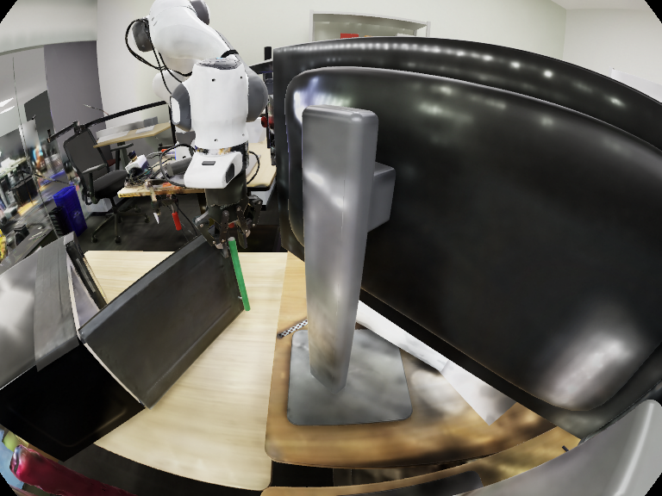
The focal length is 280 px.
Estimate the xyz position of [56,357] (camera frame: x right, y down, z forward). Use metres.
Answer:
(-0.399, 0.160, 0.234)

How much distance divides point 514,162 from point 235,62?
14.38 inches

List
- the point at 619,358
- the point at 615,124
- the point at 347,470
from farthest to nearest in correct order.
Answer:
the point at 347,470 → the point at 619,358 → the point at 615,124

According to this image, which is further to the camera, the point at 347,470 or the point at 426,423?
the point at 347,470

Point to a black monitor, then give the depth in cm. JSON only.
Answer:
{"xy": [564, 295], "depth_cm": 16.8}

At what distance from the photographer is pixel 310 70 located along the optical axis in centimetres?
28.9

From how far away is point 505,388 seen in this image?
0.871ft

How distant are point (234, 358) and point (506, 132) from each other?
624 mm

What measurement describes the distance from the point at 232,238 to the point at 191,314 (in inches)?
6.97

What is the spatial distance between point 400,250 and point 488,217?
10.6cm

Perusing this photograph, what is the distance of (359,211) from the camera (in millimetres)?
226

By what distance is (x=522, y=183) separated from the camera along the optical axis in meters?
0.17

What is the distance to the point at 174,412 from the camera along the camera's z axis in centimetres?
43.1

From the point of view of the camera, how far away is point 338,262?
0.26 m

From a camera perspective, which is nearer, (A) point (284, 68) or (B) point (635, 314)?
(B) point (635, 314)

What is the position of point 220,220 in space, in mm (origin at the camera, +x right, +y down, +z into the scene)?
(-196, -49, 459)

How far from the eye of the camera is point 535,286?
0.19 metres

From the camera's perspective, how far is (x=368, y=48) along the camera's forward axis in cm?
23.0
